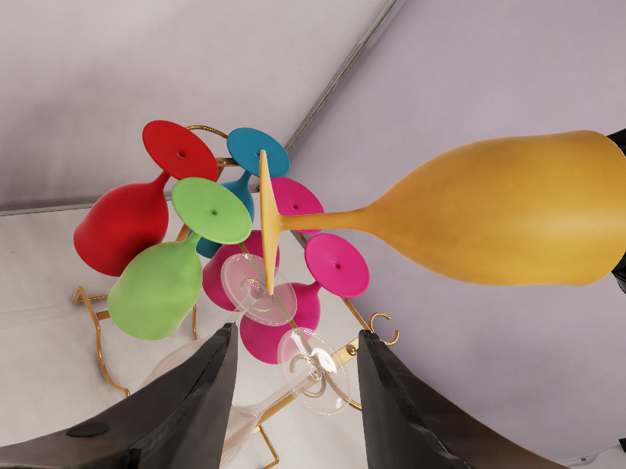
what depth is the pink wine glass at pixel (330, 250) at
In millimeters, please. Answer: Estimated at 397 mm.
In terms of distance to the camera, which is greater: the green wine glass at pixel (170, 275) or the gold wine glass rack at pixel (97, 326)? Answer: Probably the gold wine glass rack.
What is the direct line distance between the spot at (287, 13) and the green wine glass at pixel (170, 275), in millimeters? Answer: That's roughly 536 mm.
